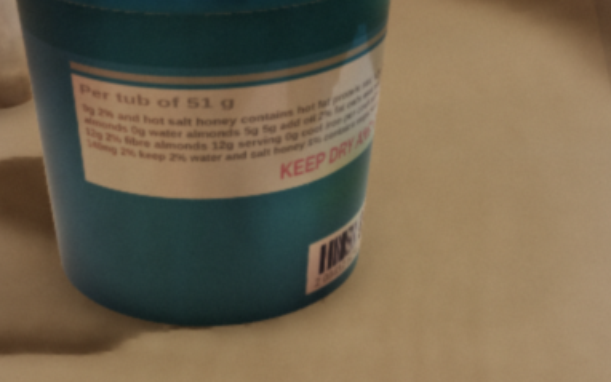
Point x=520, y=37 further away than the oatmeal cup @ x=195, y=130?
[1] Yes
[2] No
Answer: 1
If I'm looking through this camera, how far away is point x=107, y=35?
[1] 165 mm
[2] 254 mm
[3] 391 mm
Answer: 2
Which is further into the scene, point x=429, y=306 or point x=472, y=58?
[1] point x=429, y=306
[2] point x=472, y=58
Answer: 2
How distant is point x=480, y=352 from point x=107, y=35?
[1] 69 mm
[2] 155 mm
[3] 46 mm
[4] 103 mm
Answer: 4
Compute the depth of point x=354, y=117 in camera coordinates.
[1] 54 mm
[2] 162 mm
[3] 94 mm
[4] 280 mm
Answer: 4
